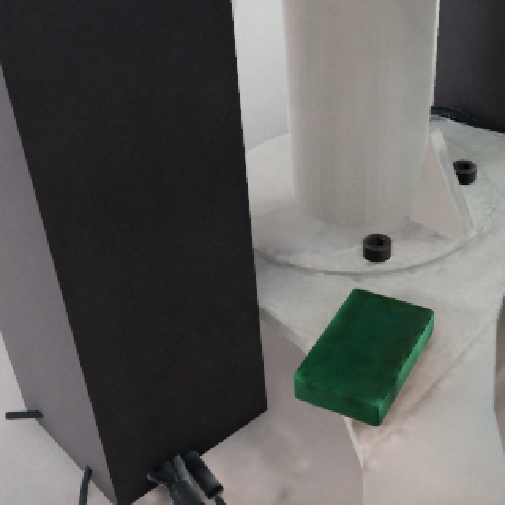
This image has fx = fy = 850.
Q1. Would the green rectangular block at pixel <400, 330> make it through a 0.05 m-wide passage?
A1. no

